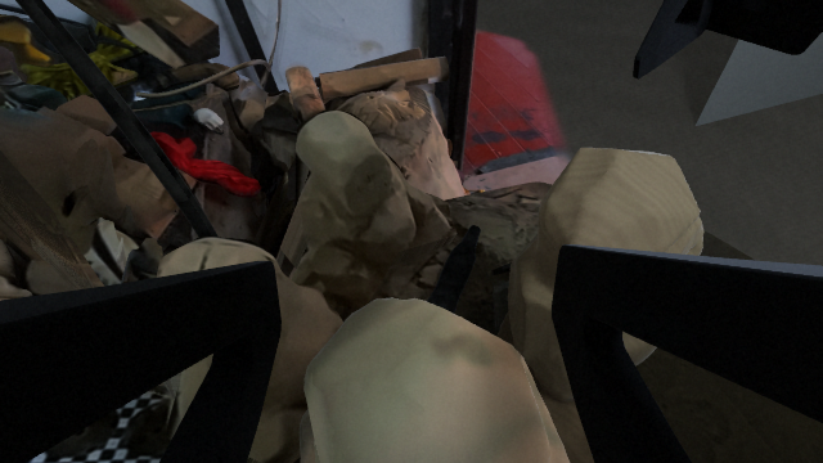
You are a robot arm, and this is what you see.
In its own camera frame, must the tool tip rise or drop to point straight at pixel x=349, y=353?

Down

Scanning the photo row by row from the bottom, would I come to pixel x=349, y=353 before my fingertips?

Yes

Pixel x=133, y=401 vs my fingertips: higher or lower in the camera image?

Lower

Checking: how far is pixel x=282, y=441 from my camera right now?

0.246 m

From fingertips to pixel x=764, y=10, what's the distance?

0.280 m

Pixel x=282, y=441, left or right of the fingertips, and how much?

Left by 0.071 m

